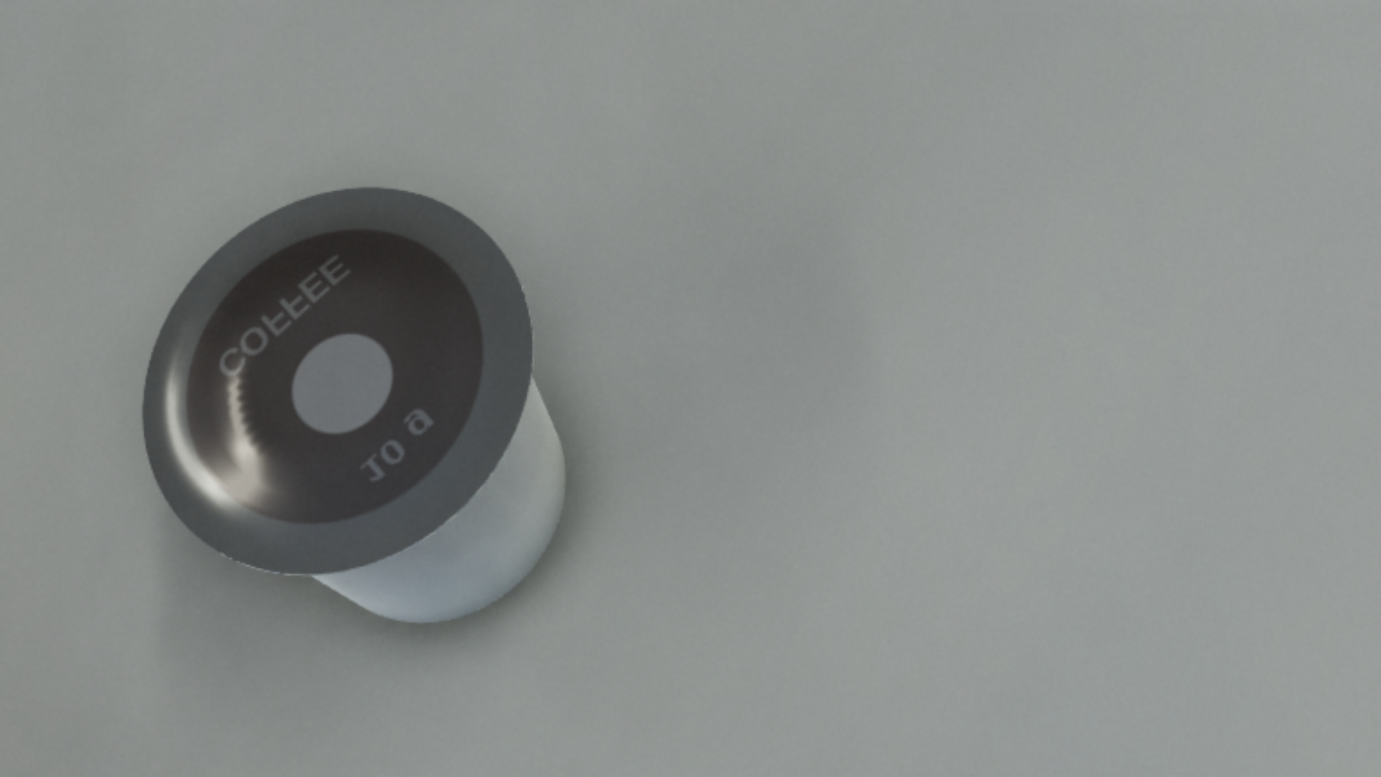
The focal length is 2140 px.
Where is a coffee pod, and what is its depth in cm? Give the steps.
Pixel: (297, 373)
Opposite edges: (167, 318), (564, 465)
Size in the image = sqrt((564 - 167)^2 + (465 - 318)^2) = 423 px
Actual size: about 5.5 cm
Distance from the camera = focal length * actual size / size in the image = 2140 * 5.5 / 423 = 27.8 cm
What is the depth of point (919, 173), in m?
0.300
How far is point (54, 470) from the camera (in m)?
0.314
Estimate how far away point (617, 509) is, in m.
0.292
